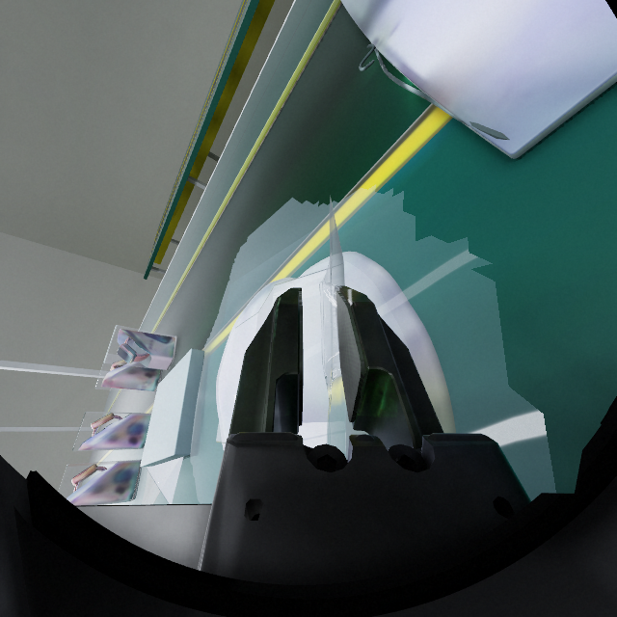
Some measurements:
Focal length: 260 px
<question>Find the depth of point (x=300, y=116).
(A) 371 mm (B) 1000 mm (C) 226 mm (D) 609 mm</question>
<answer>(A) 371 mm</answer>
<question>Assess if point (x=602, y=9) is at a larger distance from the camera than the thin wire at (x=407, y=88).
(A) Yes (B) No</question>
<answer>(B) No</answer>
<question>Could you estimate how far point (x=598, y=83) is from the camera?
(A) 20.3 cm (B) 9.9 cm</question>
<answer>(B) 9.9 cm</answer>
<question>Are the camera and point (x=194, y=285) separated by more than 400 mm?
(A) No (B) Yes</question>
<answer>(B) Yes</answer>
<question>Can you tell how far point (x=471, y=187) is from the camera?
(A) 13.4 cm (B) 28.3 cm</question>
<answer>(A) 13.4 cm</answer>
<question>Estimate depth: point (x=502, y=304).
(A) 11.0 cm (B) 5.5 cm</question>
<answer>(A) 11.0 cm</answer>
